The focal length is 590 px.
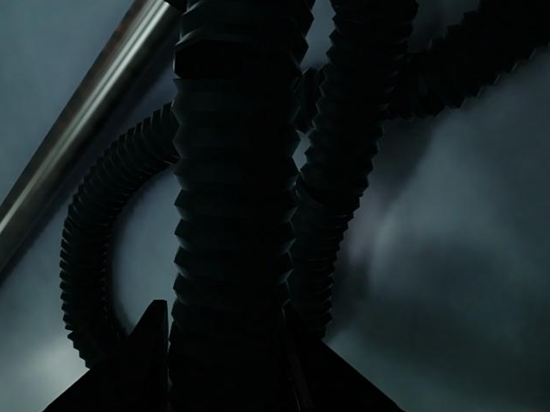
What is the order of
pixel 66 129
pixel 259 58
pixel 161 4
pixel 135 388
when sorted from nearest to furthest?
pixel 135 388, pixel 259 58, pixel 161 4, pixel 66 129

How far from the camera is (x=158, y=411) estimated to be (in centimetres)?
17.3

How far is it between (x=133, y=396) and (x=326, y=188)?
17.3 centimetres

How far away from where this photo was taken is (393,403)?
0.476 feet

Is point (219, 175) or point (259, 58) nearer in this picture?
point (219, 175)

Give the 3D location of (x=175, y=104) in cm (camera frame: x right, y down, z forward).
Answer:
(-2.7, -2.7, 15.7)

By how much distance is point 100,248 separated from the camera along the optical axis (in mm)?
433

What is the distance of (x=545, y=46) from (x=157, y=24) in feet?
0.684

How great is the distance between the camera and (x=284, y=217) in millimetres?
164

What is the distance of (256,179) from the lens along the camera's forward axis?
6.03 inches

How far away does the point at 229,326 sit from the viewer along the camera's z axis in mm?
164

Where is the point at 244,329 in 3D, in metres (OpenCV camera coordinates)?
(-0.009, 0.035, 0.165)

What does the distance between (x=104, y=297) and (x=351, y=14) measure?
30.0 centimetres

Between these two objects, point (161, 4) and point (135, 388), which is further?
point (161, 4)

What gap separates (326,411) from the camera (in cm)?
14.0

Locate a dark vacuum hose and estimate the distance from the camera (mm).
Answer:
(258, 264), 161 mm

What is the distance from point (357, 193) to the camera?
300 millimetres

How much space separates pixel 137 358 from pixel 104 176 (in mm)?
257
